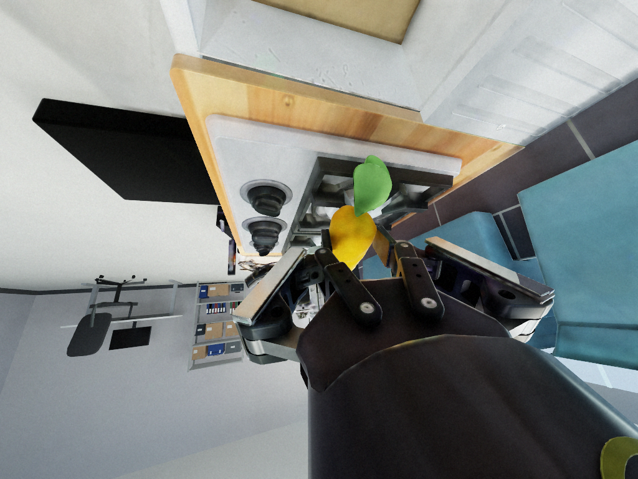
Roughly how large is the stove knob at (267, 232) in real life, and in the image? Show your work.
Physical span ≈ 3.9 cm
Edge pixels: (249, 232), (279, 232)
Span in the image = 279 − 249 = 30 px
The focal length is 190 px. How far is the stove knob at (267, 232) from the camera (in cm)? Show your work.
Depth = focal length × physical span / span in the image = 190 × 3.9 / 30 = 24.7 cm
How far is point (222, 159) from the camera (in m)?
0.139
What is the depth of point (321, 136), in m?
0.141
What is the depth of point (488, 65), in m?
0.109
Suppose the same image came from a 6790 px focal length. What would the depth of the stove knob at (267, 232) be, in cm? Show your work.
Depth = focal length × physical span / span in the image = 6790 × 3.9 / 30 = 882.7 cm
